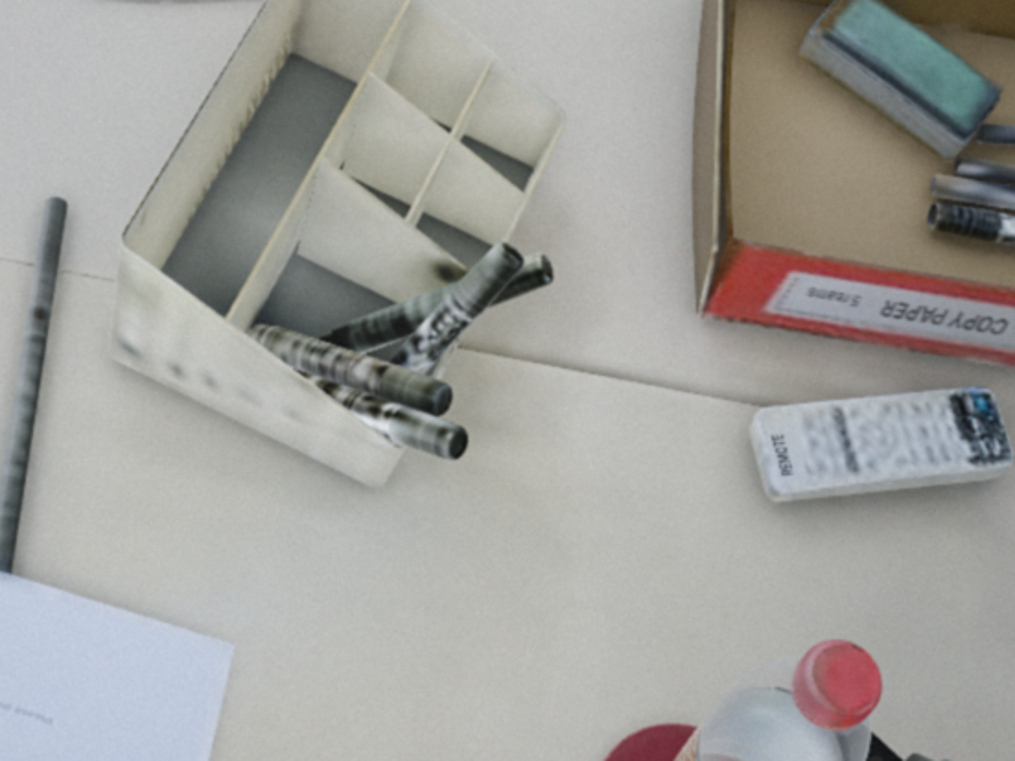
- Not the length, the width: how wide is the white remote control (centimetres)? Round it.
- About 5 centimeters across.
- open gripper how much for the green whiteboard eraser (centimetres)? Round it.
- It measures about 5 centimeters.
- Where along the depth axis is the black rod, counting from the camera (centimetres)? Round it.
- It's 108 centimeters away.
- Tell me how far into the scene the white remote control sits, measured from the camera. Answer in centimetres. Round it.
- Its depth is about 109 centimeters.
